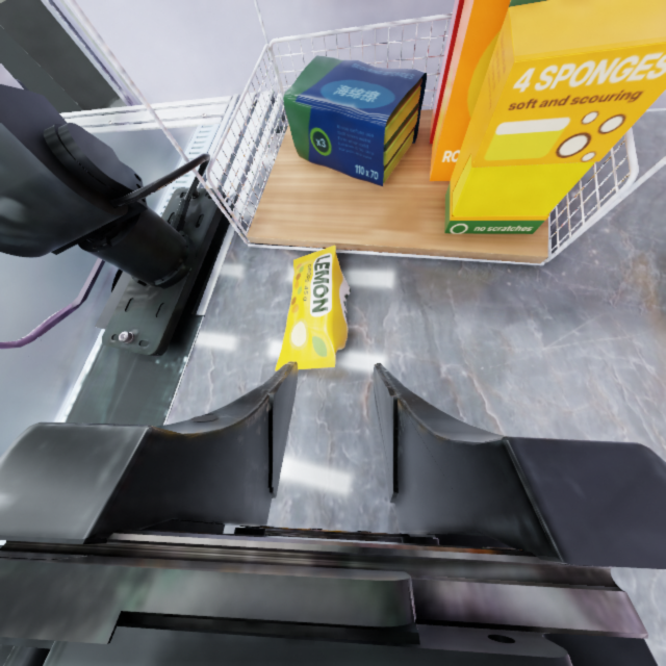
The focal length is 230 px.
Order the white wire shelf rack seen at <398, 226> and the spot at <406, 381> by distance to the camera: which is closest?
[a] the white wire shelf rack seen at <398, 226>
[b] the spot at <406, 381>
b
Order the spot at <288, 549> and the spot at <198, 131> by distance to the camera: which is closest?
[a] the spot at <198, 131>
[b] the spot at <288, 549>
b
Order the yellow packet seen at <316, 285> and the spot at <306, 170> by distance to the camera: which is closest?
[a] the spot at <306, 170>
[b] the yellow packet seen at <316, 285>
b
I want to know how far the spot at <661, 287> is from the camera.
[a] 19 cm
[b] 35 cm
a
